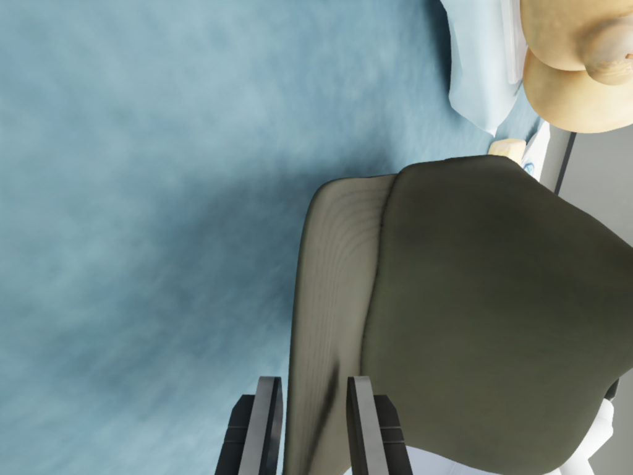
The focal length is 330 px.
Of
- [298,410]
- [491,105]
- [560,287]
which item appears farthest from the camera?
[491,105]

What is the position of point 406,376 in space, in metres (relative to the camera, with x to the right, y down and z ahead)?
(0.038, 0.058, 0.136)

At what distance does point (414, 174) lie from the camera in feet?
0.546

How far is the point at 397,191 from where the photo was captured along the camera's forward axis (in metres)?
0.163

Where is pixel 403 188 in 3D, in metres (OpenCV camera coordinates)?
(0.044, -0.025, 0.163)

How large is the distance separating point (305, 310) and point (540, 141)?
1.896 ft

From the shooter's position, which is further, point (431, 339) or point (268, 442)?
point (431, 339)

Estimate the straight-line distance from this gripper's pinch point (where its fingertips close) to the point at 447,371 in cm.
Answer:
6.0

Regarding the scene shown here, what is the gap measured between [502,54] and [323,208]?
0.622ft

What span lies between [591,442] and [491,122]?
1242mm

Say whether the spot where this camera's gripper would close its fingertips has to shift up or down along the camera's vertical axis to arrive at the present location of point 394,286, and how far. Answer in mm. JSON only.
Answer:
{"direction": "up", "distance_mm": 36}

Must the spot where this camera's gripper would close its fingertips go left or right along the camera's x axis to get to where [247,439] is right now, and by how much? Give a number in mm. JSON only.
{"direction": "left", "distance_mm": 18}

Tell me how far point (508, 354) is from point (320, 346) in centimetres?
8.4

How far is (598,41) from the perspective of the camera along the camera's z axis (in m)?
0.141

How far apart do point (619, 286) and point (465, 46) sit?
16.5 centimetres

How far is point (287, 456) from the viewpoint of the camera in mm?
70

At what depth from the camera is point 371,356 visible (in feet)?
0.453

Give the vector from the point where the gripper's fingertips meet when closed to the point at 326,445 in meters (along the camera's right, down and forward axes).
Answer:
(0.004, 0.019, 0.012)

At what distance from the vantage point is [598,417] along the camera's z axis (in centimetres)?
108.6

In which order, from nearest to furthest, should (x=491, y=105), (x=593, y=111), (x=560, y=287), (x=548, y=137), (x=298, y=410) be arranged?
(x=298, y=410), (x=560, y=287), (x=593, y=111), (x=491, y=105), (x=548, y=137)

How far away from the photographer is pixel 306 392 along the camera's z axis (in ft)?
0.252

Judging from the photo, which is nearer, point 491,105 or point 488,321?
point 488,321

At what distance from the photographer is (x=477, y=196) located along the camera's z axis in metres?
0.154

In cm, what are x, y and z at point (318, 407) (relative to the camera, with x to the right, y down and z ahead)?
(0.0, 4.7, 9.1)

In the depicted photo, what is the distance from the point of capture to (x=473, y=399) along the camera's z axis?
0.439 ft

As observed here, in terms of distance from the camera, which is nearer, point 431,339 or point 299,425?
point 299,425
